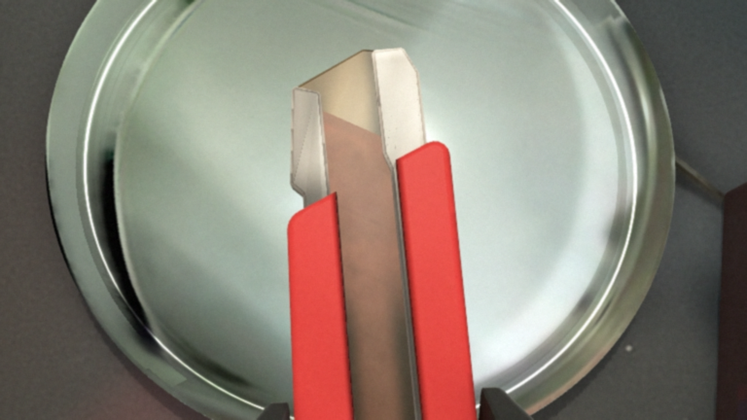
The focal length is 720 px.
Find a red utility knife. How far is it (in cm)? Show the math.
Position in the image: (373, 327)
Opposite edges: (287, 239), (458, 233)
Size in the image = √((458 − 287)² + (239 − 233)²) = 171 px
True size ≈ 2.7 cm
Distance = focal length × true size / size in the image = 720 × 2.7 / 171 = 11.4 cm
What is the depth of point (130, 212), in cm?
19.1
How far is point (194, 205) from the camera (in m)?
0.192
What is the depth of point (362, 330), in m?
0.116
